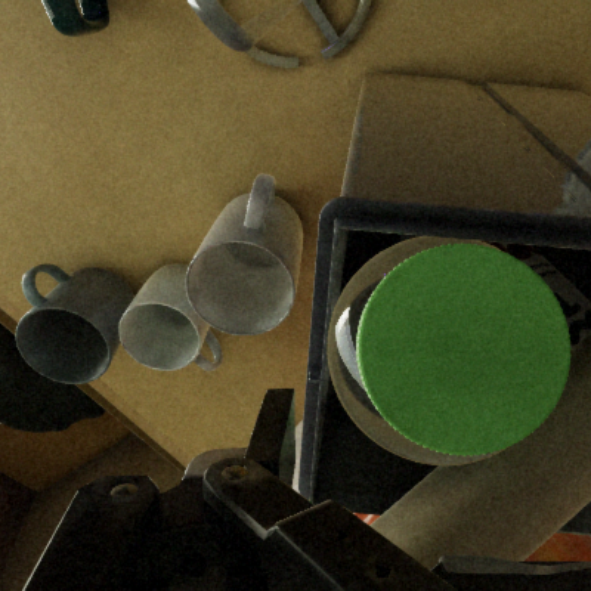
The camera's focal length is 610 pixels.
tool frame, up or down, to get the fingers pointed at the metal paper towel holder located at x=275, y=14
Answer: Up.
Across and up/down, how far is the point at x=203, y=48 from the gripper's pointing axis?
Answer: 154 millimeters to the left and 136 millimeters up.
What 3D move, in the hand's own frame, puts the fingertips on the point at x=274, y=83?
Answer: 96 millimeters to the left, 108 millimeters up and 399 millimeters forward.
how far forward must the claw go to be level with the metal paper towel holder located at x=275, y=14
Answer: 171 millimeters.
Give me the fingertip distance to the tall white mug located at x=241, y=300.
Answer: 401 millimeters.
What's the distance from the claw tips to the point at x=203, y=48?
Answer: 444 millimeters.
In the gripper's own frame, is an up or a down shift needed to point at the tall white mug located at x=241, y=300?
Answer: Down.
